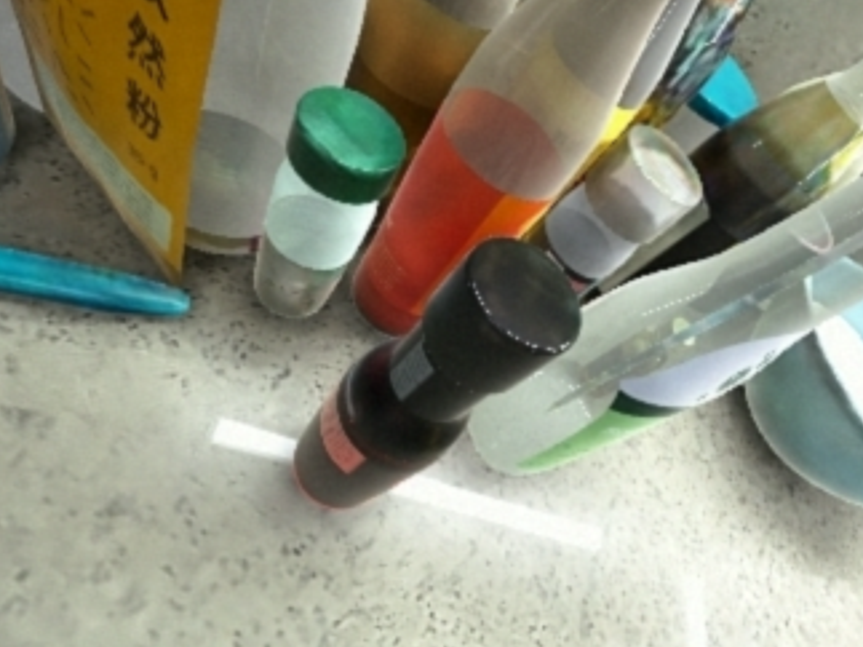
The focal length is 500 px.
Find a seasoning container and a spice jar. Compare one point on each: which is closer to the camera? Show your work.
Seasoning container: at (586, 220), depth ≈ 25.5 cm
Spice jar: at (313, 263), depth ≈ 21.6 cm
Compare the depths: 21.6 < 25.5
Answer: spice jar
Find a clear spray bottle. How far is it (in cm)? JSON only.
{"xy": [693, 327], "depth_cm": 17.8}
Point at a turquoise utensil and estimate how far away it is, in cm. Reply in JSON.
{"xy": [164, 300], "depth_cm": 22.4}
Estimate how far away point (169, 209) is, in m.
0.202
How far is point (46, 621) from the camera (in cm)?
17.1
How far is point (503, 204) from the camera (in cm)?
19.1
